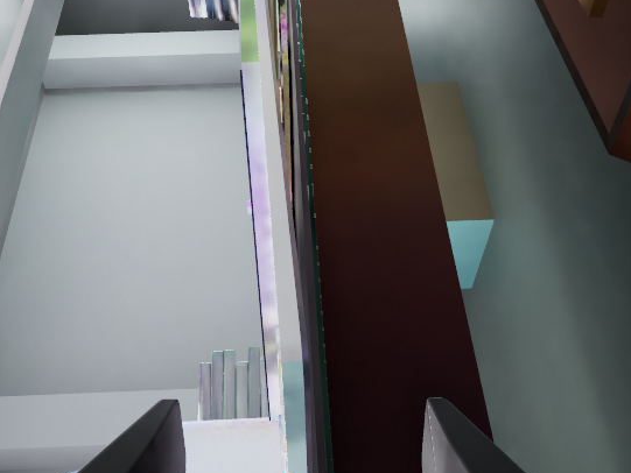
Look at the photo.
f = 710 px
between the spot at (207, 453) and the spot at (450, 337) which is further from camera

spot at (207, 453)

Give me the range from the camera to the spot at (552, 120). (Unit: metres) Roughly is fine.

1.96

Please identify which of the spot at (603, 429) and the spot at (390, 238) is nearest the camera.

spot at (390, 238)

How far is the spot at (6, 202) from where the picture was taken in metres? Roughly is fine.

1.24

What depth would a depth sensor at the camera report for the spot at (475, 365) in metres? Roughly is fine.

0.15

